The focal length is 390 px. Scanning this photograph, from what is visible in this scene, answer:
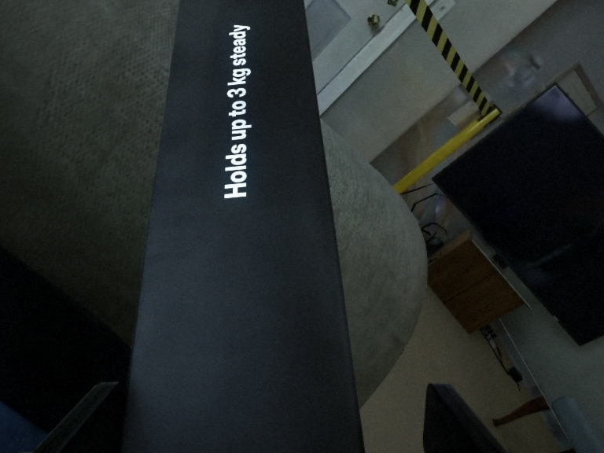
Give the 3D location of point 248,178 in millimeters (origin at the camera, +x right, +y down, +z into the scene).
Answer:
(-20, -18, 141)

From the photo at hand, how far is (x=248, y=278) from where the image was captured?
122 millimetres

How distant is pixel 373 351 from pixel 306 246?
0.300 meters

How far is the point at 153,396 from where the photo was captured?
0.107 meters

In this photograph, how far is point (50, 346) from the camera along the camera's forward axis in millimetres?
167

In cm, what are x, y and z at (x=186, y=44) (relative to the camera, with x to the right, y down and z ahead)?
(-5.5, -8.6, 18.2)

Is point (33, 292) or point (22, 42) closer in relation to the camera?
point (33, 292)

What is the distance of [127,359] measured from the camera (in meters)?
0.216

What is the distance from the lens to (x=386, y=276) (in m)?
0.385

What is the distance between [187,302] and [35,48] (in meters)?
0.206

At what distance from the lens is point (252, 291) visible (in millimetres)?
120

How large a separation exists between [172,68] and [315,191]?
9.5 cm

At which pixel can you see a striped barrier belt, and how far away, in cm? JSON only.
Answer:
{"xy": [442, 47], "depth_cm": 149.9}

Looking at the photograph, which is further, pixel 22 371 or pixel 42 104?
pixel 42 104

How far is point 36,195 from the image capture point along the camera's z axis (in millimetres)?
241

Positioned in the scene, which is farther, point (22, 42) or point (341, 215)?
point (341, 215)

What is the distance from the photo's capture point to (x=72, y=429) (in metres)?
0.084

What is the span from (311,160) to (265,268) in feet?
0.151
